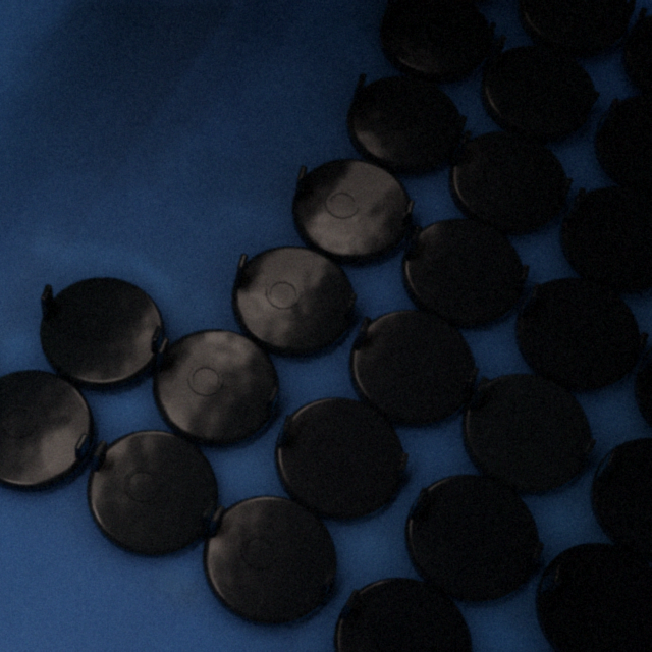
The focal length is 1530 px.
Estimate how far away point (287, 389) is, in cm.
27.5
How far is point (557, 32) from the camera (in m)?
0.31
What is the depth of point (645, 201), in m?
0.29
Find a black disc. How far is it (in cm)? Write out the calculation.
Pixel: (224, 402)
Edges: (152, 388), (278, 388)
Span in the image = 278 - 152 = 126 px
Actual span ≈ 2.2 cm
Depth = focal length · actual span / span in the image = 1530 · 2.2 / 126 = 26.7 cm
